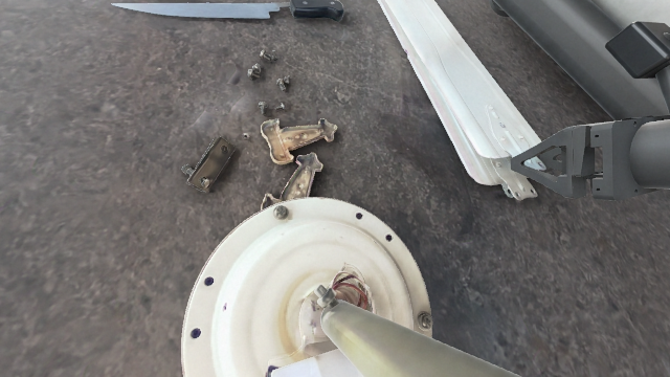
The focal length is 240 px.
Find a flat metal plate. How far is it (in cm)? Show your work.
Location: (205, 169)
Edges: (190, 186), (221, 138)
Apparent size = sqrt((221 - 190)**2 + (186 - 138)**2) = 57 px
Actual size ~ 6.1 cm
Depth = focal length * actual size / apparent size = 240 * 6.1 / 57 = 25.7 cm
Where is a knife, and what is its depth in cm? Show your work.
Location: (195, 9)
Edges: (112, 4), (344, 11)
Apparent size = sqrt((344 - 112)**2 + (11 - 4)**2) = 232 px
Actual size ~ 31.6 cm
Depth = focal length * actual size / apparent size = 240 * 31.6 / 232 = 32.7 cm
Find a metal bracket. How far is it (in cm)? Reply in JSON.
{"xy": [280, 153], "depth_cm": 28.0}
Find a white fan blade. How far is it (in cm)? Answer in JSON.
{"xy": [473, 104], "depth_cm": 33.4}
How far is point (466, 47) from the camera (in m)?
0.40
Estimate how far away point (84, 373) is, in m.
0.18
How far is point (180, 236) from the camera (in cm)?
23.1
